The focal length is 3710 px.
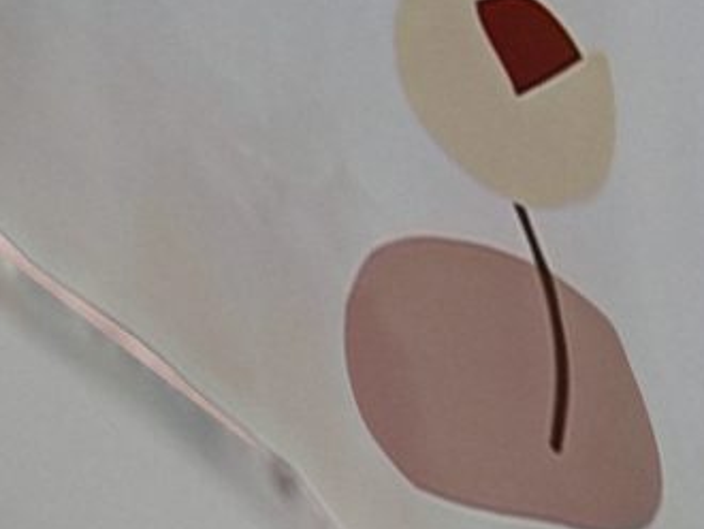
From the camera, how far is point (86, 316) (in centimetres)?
145.2

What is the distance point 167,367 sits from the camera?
142.6cm

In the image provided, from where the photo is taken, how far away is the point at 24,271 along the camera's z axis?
4.835 feet

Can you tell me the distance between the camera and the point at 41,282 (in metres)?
1.468

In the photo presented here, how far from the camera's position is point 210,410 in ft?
4.631

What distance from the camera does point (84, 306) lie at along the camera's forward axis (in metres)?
1.453

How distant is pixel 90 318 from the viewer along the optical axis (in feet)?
4.760

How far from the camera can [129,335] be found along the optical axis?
1.439m
